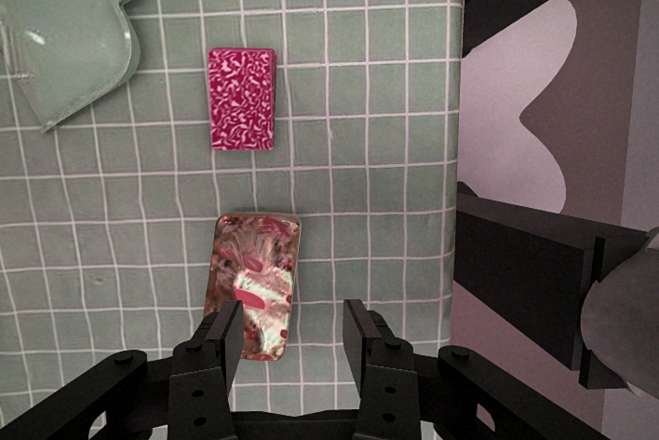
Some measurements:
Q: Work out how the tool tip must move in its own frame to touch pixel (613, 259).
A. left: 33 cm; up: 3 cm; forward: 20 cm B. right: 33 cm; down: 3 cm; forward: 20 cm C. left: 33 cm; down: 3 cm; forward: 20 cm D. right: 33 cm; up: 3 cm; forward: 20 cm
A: B
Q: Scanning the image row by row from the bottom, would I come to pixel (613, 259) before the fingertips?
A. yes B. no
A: B
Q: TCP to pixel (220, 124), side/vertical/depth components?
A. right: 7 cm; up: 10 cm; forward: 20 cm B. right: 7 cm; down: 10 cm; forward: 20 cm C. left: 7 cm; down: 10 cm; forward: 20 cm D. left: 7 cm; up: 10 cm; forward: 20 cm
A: D
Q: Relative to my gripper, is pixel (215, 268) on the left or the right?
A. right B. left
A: B
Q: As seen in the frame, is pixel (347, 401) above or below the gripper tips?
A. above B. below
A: B
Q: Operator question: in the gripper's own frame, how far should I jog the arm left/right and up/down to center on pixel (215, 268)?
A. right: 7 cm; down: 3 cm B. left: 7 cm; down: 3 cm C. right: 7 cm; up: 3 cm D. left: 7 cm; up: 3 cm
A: B
